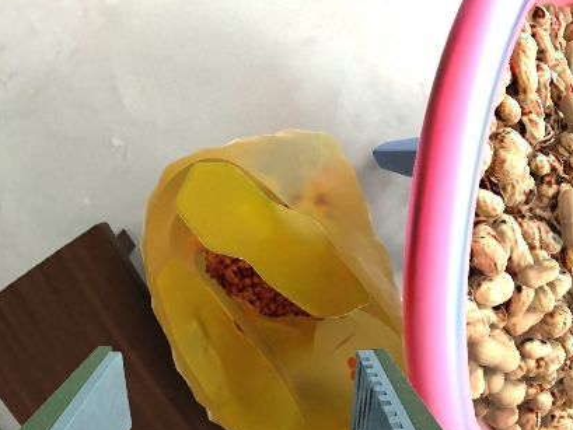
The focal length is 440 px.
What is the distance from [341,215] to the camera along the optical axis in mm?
365

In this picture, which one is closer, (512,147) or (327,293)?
(512,147)

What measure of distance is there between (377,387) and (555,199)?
0.17m

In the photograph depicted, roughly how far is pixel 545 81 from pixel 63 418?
0.793ft

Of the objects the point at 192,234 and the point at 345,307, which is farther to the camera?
the point at 192,234

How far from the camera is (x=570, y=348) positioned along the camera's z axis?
20.4 cm

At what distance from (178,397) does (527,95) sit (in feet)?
1.22

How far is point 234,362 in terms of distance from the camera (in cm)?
35.1

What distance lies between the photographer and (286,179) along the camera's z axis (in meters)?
0.33

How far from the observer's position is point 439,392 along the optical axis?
0.475 feet

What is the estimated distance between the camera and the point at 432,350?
0.468 ft

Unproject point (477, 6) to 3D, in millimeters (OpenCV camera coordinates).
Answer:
(66, -72, 129)

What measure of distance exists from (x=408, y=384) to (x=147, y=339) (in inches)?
13.15

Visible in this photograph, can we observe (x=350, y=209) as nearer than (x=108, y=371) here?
No

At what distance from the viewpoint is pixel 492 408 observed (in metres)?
0.20

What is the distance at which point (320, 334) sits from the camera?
0.51 metres

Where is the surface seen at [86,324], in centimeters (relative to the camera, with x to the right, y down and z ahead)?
(-18.5, 10.0, 36.8)
